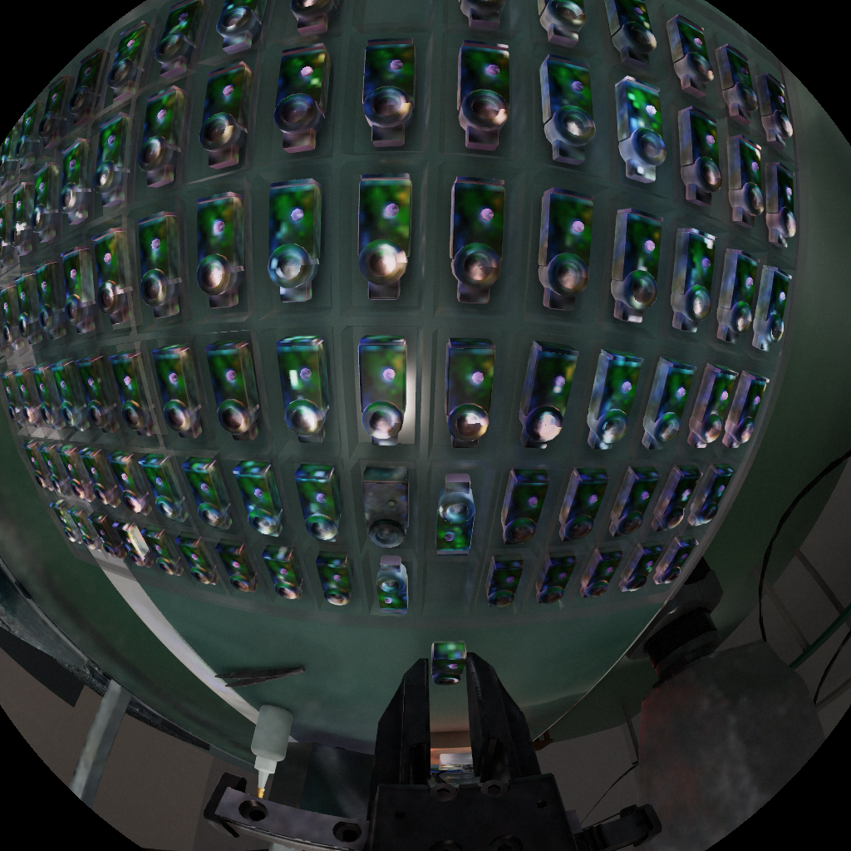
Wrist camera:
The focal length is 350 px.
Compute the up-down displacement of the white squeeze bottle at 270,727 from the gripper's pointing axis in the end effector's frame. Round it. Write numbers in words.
Down: twenty-one centimetres
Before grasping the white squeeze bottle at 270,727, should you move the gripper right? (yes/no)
No
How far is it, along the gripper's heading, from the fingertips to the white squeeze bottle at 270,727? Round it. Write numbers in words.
Nine centimetres
